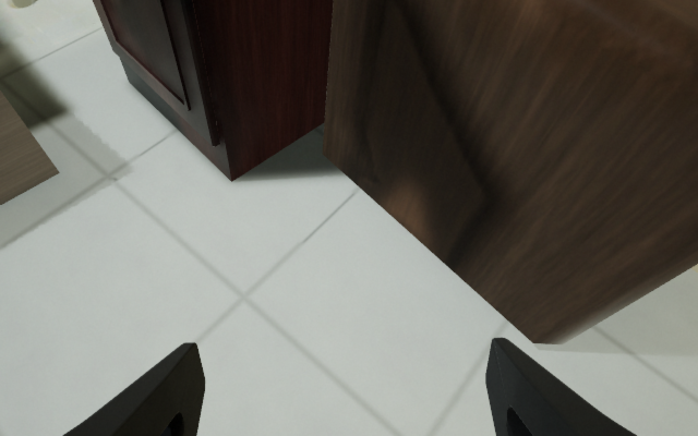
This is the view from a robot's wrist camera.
the spot at column 188, row 15 depth estimate: 52.1 centimeters
closer: the spot at column 111, row 17 or the spot at column 502, row 374: the spot at column 502, row 374
nearer to lens (the spot at column 194, row 367 / the spot at column 151, row 68): the spot at column 194, row 367
depth order the spot at column 187, row 1 vs the spot at column 17, row 160 - farther: the spot at column 17, row 160
spatial distance the spot at column 188, row 15 to the spot at column 187, row 1: 1.7 centimeters
